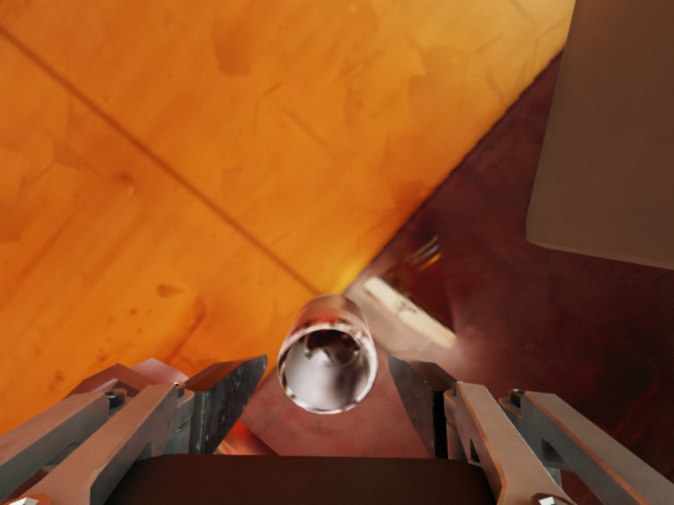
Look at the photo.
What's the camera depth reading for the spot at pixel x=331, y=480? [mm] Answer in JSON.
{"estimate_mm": 35}
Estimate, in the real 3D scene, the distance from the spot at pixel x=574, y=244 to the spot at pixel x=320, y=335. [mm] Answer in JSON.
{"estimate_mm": 151}
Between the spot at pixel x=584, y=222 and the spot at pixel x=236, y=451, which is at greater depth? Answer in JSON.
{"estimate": "spot at pixel x=236, y=451"}
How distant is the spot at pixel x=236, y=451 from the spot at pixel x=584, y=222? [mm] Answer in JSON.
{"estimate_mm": 230}
